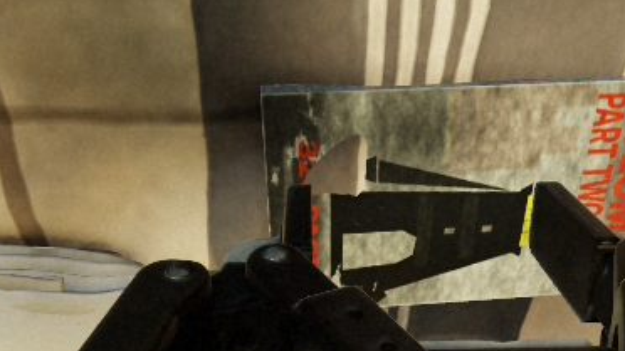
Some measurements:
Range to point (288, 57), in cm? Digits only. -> 21.0
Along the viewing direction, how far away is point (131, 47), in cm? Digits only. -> 20.4
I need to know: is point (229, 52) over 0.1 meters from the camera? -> yes
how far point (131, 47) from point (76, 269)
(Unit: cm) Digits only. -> 10.0
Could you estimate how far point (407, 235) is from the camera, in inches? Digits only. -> 9.6
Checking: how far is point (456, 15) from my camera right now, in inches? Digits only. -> 8.0
